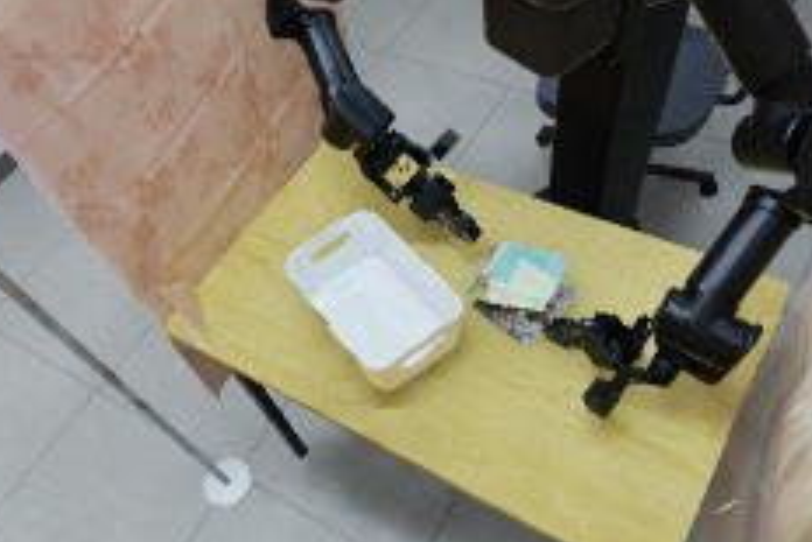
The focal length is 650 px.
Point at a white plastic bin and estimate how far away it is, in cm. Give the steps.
Location: (355, 298)
Edges: (315, 237), (436, 359)
Apparent size = sqrt((436 - 315)^2 + (359 - 237)^2) = 172 px
Physical size ≈ 32.3 cm
Depth = focal length * physical size / apparent size = 650 * 32.3 / 172 = 122.1 cm
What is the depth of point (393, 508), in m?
1.804
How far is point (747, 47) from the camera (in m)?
0.769
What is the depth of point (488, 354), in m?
1.159
